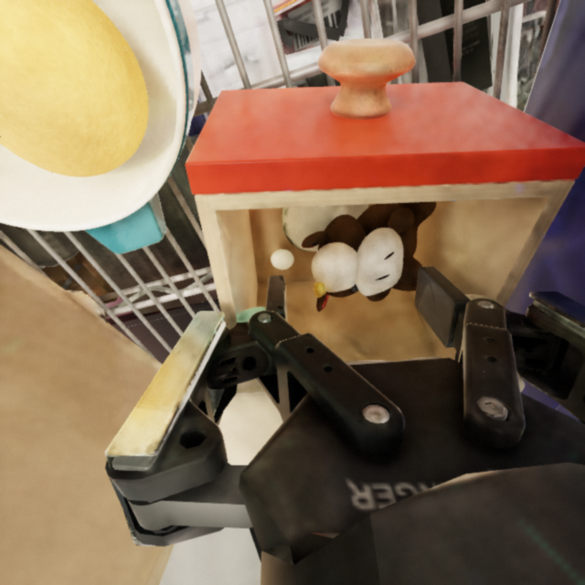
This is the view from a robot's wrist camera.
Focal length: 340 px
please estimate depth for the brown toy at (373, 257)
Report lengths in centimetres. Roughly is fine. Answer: 15 centimetres, roughly.
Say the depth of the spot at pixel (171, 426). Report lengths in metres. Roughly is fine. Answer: The camera is 0.08 metres from the spot at pixel (171, 426).
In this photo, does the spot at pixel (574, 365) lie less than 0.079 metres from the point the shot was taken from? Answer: Nope.
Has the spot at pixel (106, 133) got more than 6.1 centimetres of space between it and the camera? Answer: Yep.
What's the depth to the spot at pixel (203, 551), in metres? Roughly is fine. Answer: The depth is 0.86 metres.
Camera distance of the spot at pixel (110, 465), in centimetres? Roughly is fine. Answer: I'd say 7 centimetres.
